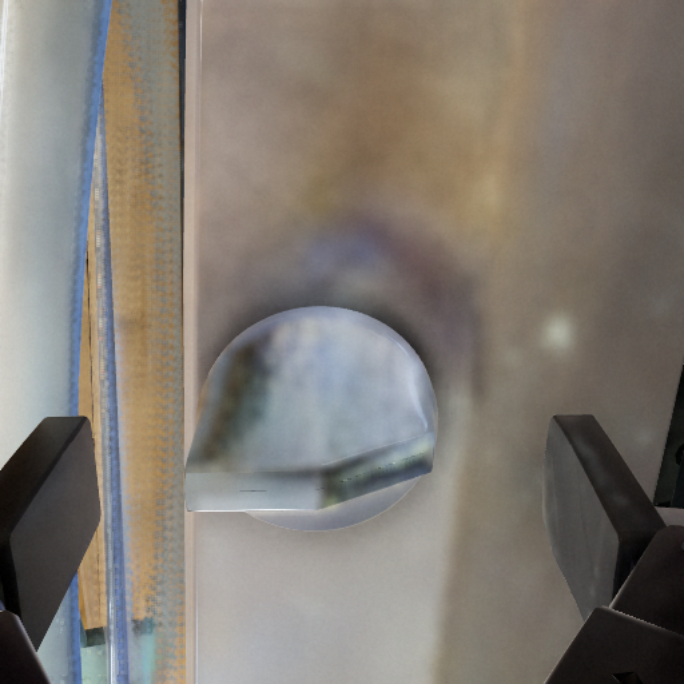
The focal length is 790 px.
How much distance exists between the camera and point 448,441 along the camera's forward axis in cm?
16.4

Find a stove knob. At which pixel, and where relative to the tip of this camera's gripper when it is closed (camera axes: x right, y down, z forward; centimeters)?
[287,390], offset (-0.5, -1.0, -0.8)

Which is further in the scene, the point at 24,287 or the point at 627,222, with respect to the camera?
the point at 24,287

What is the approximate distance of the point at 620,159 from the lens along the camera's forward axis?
15.0 centimetres

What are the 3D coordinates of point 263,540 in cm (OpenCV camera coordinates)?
(-1.7, 4.3, 17.3)

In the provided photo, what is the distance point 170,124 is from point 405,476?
0.15m

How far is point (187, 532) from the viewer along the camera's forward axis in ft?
0.63

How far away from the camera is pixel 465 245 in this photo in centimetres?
15.0

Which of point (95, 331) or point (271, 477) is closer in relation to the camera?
point (271, 477)

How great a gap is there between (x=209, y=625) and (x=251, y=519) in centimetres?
3.1

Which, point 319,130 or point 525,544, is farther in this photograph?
point 525,544

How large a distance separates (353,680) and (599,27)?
150mm

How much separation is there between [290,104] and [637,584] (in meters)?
0.10

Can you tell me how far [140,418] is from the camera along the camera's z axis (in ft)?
1.22

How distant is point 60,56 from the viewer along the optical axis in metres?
0.18

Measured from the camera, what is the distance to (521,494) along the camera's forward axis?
6.79 inches

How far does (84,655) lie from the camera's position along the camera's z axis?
0.58 metres

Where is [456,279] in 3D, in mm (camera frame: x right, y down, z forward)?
(22, -12, 152)
